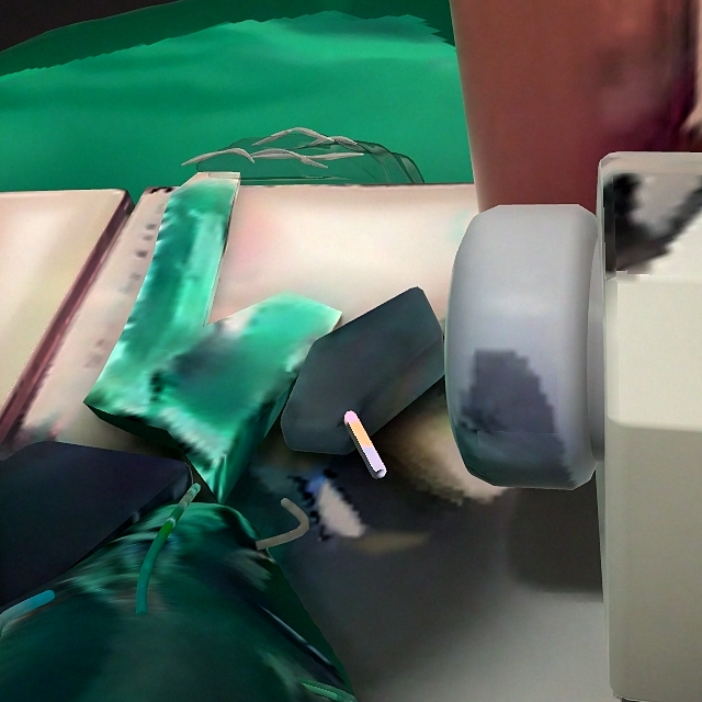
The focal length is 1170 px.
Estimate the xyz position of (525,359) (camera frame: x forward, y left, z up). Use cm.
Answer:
(27.9, -4.2, -0.2)

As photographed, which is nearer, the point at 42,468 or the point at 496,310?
the point at 496,310

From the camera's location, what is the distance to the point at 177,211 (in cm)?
53.2

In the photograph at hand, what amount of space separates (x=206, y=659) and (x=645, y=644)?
4.54 inches

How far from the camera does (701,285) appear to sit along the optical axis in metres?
0.242

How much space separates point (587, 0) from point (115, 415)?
8.72 inches

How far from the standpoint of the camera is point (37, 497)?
40.1cm

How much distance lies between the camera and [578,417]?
11.13 inches

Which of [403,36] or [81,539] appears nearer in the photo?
[81,539]

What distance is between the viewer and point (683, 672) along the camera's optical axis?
306mm

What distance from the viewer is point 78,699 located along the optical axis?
24.8 centimetres

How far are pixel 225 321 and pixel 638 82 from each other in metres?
0.202

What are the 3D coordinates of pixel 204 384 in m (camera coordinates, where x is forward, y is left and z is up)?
(0.435, 0.054, -0.012)

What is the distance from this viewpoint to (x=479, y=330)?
282 mm

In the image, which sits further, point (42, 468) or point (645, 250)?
point (42, 468)

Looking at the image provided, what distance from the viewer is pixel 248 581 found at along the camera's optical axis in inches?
13.00

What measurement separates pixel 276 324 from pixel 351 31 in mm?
539
